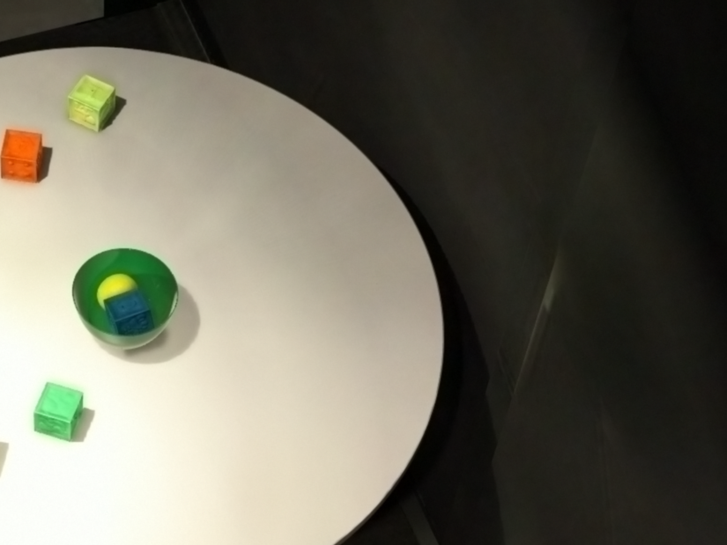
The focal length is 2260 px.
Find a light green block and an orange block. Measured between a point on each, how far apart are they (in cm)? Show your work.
Light green block: pixel (85, 100), depth ≈ 344.4 cm
Orange block: pixel (23, 150), depth ≈ 338.1 cm
Offset in the image plane ≈ 11.7 cm
Depth offset = 344.4 - 338.1 = 6.3 cm
Distance = √(offset in the image plane² + depth offset²) = √(11.7² + 6.3²) = 13.3 cm
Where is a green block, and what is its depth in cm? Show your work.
Pixel: (54, 408)
Opposite edges: (50, 435), (65, 387)
Size in pixels = √((65 - 50)² + (435 - 387)²) = 50 px
Actual size ≈ 7.4 cm
Depth = focal length × actual size / size in pixels = 2260 × 7.4 / 50 = 334.5 cm
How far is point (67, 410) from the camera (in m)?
3.16
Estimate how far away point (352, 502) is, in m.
3.20
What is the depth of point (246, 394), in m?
3.27
